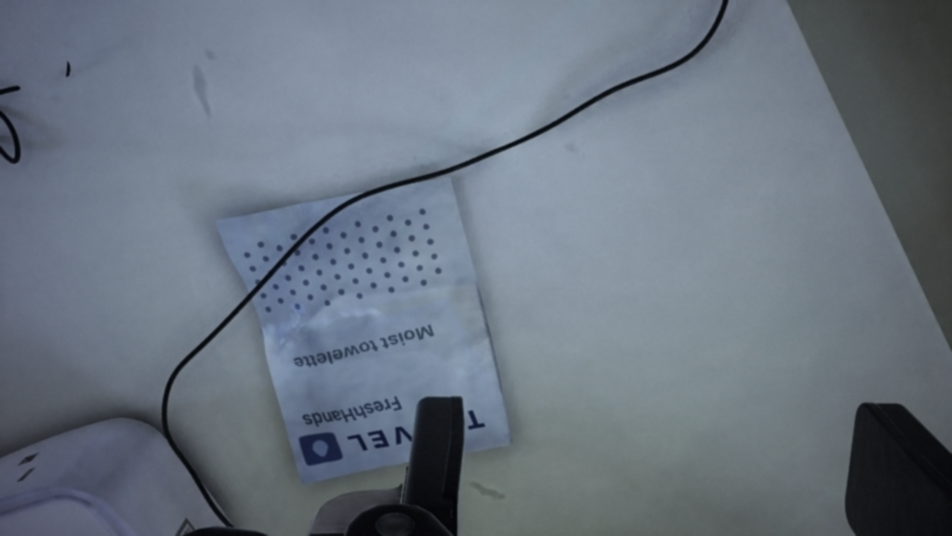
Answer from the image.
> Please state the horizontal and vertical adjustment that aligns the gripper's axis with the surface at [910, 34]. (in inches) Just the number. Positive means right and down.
5.9, -2.0
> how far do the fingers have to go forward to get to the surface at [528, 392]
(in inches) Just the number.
3.5
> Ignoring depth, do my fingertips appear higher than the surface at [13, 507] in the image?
yes
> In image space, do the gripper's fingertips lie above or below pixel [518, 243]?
below
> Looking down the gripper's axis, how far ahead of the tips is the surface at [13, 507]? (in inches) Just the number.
2.1
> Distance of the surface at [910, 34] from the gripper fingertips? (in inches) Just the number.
12.2
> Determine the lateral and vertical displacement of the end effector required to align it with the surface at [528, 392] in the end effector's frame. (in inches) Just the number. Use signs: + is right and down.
-0.6, 1.3
